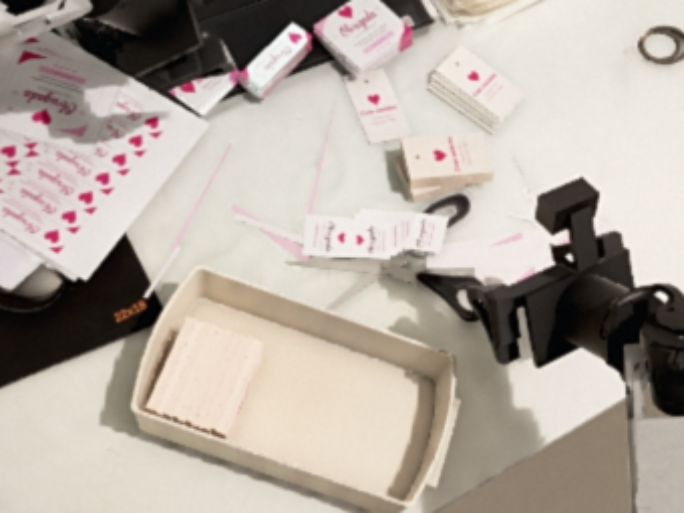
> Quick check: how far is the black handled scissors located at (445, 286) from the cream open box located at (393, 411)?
0.138 m
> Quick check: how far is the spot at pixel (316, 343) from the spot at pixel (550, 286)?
0.248 m
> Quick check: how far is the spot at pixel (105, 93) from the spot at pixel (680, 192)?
0.612 m
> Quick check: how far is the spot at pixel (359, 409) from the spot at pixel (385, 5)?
0.469 m
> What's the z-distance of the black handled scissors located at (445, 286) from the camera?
0.924 m
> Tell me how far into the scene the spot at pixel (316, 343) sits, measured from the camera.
0.884 m
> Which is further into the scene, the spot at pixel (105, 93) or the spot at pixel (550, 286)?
the spot at pixel (105, 93)
